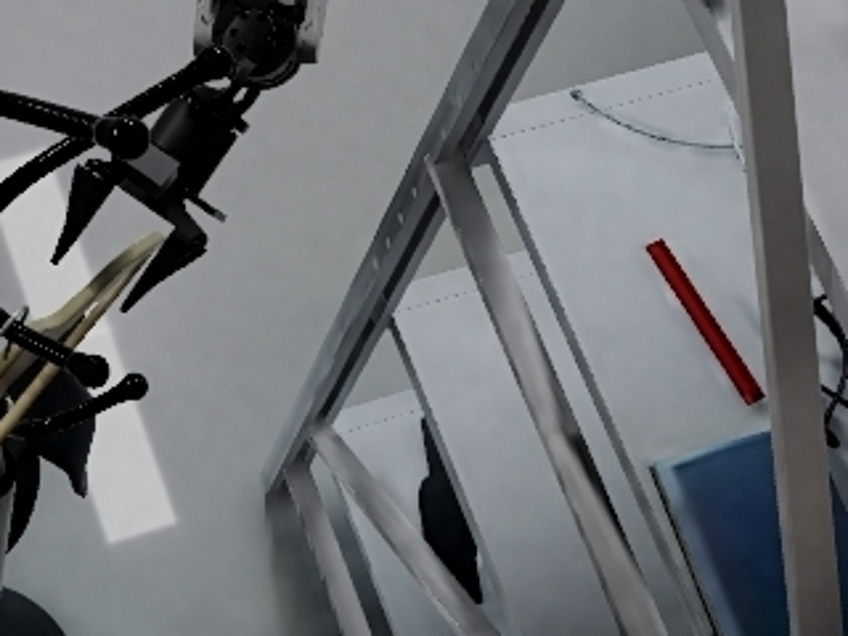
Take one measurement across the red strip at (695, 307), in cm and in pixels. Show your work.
Actual size ≈ 16.2 cm
Edges: (652, 241), (757, 402)
Size in pixels = √((757 - 652)² + (402 - 241)²) = 192 px
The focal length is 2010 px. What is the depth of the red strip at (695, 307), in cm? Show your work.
Distance = focal length · actual size / size in pixels = 2010 · 16.2 / 192 = 169.6 cm
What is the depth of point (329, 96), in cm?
297.9
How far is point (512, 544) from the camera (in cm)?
205.9
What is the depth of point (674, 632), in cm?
203.6
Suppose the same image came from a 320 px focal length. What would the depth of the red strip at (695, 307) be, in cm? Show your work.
Distance = focal length · actual size / size in pixels = 320 · 16.2 / 192 = 27.0 cm
